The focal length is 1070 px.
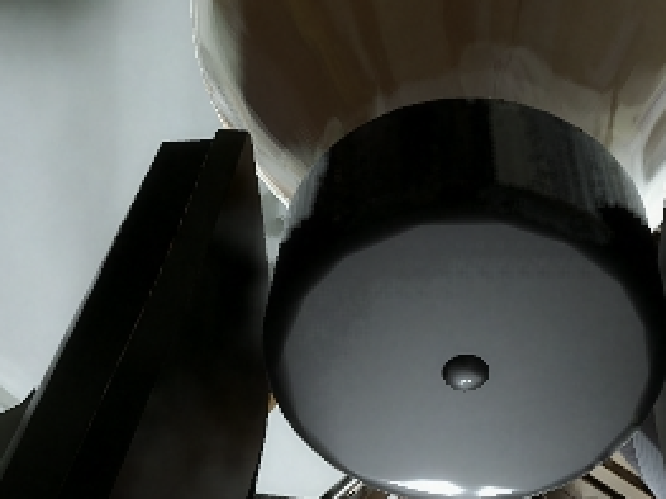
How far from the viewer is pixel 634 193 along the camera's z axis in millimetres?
79

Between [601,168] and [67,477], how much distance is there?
0.136 ft

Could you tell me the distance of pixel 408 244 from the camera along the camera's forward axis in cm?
7.0

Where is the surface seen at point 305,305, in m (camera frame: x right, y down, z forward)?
(-0.002, 0.004, 0.074)

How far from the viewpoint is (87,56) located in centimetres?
38.0

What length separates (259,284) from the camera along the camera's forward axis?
0.083 metres

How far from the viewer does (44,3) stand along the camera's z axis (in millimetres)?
369

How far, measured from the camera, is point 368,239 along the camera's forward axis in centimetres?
7.0

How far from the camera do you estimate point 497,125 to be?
74 millimetres

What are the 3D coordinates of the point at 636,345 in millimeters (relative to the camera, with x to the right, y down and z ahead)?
(21, 7, 73)

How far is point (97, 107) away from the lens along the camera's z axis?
0.392 meters

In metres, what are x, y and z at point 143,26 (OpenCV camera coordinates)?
(-0.065, -0.077, 0.369)

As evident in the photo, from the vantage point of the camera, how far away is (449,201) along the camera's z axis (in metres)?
0.068
